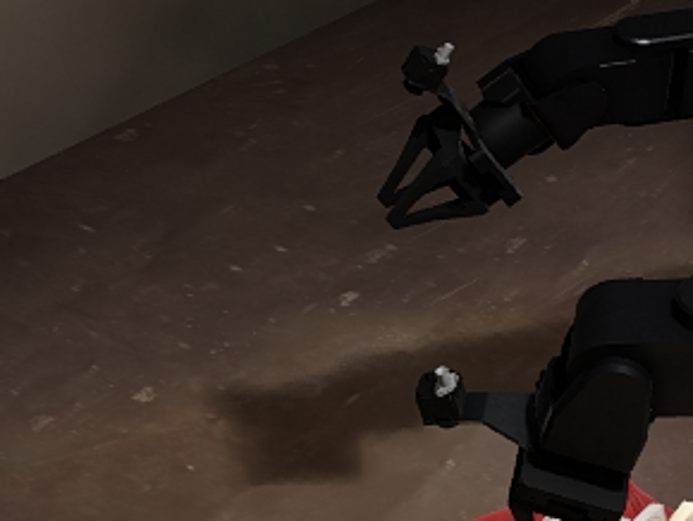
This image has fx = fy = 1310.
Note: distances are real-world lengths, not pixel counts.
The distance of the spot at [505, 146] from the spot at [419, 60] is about 10.2 cm.
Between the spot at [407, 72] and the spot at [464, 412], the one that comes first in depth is the spot at [464, 412].
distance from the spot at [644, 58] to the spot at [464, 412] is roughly 35.8 cm
